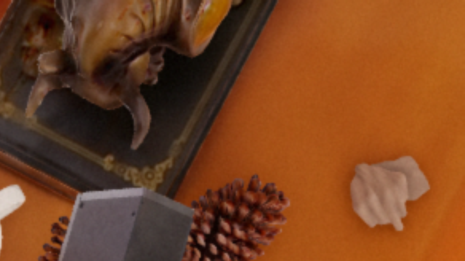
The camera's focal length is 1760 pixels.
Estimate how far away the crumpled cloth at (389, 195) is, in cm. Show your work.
Actual size: about 7.1 cm
Edges: (351, 202), (429, 188)
Size in the image = sqrt((429 - 351)^2 + (202 - 188)^2) = 79 px
Depth = focal length * actual size / size in the image = 1760 * 7.1 / 79 = 158.2 cm
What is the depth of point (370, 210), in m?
1.484
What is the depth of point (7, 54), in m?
1.442
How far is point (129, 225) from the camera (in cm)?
114.5
